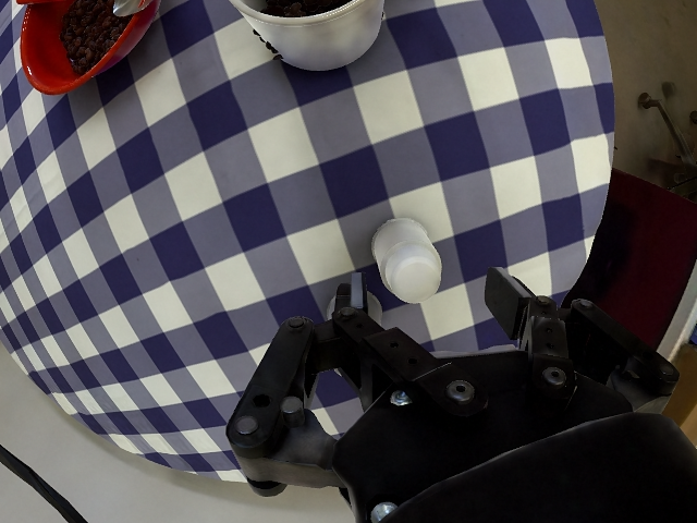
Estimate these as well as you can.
Depth to the red bowl at [50, 68], please.
About 16.4 cm.
Depth to the white shaker at [408, 253], please.
About 18.5 cm.
Depth to the spot at pixel [347, 301], please.
About 13.8 cm.
Depth to the spot at pixel [20, 258], please.
About 26.2 cm.
Depth to the spot at pixel [393, 144], please.
About 22.4 cm.
Depth to the spot at pixel [209, 518], please.
About 41.4 cm.
Quick one: depth of the spot at pixel [154, 39]?
About 19.2 cm.
